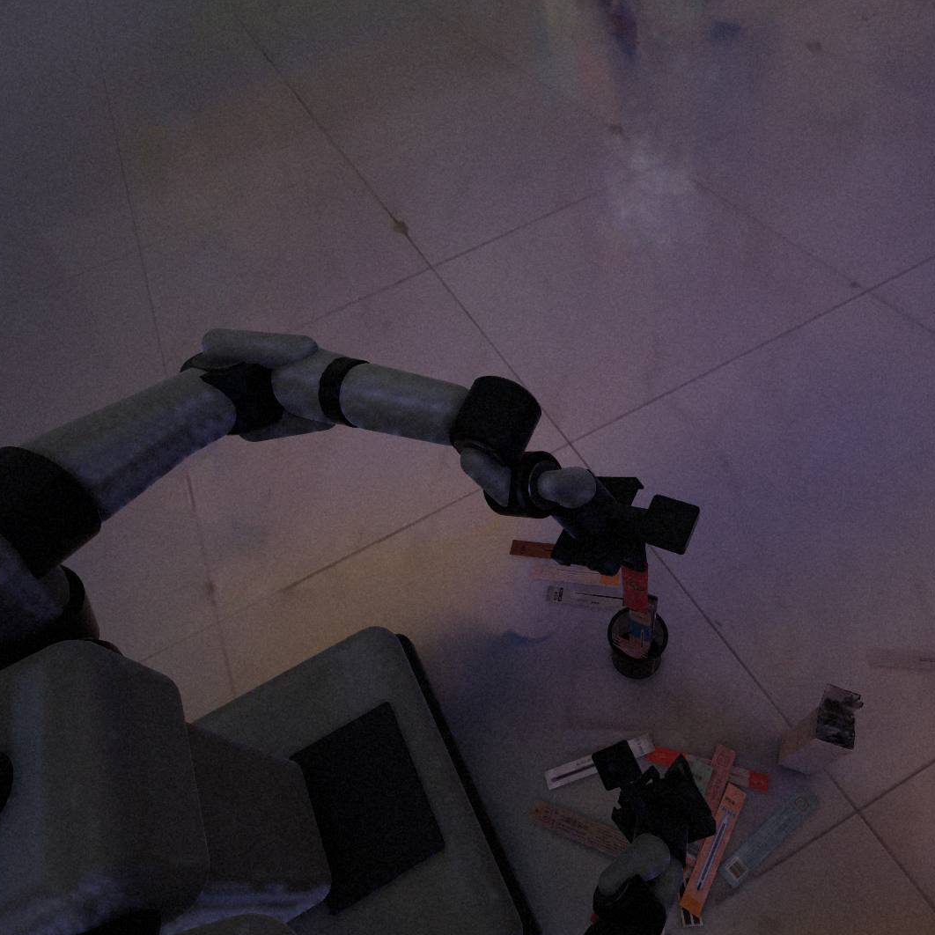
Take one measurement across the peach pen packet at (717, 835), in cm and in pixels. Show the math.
True span ≈ 17.4 cm
Opposite edges: (688, 911), (736, 788)
Span in pixels = √((736 - 688)² + (911 - 788)²) = 132 px
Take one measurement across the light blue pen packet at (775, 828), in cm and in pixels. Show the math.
True span ≈ 17.1 cm
Opposite edges: (726, 878), (811, 793)
Span in pixels = √((811 - 726)² + (878 - 793)²) = 120 px
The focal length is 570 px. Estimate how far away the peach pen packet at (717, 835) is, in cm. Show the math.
Depth = focal length · true span / span in pixels = 570 · 17.4 / 132 = 75.1 cm
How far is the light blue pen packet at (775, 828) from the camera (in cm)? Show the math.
Depth = focal length · true span / span in pixels = 570 · 17.1 / 120 = 81.2 cm
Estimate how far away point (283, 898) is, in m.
0.565
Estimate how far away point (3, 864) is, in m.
0.331
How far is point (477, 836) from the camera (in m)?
0.706
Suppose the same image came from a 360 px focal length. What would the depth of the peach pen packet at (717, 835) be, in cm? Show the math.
Depth = focal length · true span / span in pixels = 360 · 17.4 / 132 = 47.5 cm
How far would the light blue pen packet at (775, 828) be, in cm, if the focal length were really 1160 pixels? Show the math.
Depth = focal length · true span / span in pixels = 1160 · 17.1 / 120 = 165.3 cm
